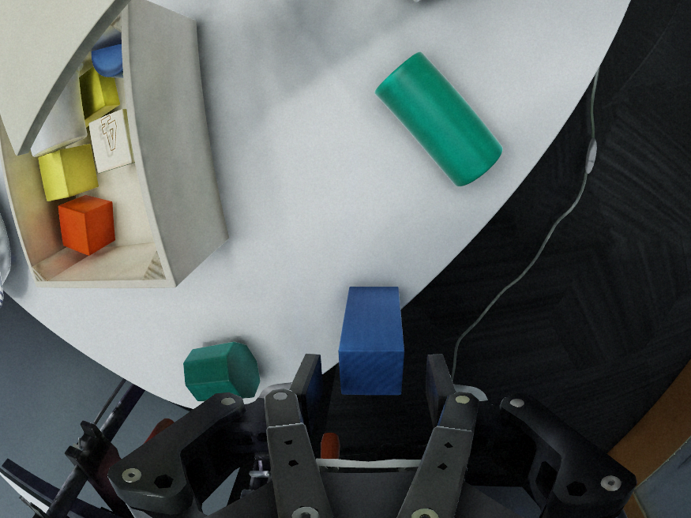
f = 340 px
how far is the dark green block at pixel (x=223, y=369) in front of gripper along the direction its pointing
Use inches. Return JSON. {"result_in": 1.1}
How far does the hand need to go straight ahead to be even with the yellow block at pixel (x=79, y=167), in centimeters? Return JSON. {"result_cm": 1.1}
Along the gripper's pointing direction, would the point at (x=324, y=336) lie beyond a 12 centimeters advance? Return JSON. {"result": false}
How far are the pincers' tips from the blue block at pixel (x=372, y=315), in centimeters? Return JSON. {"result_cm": 2.8}
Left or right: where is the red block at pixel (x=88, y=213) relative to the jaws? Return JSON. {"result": "left"}
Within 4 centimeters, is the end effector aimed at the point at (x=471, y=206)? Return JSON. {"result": false}
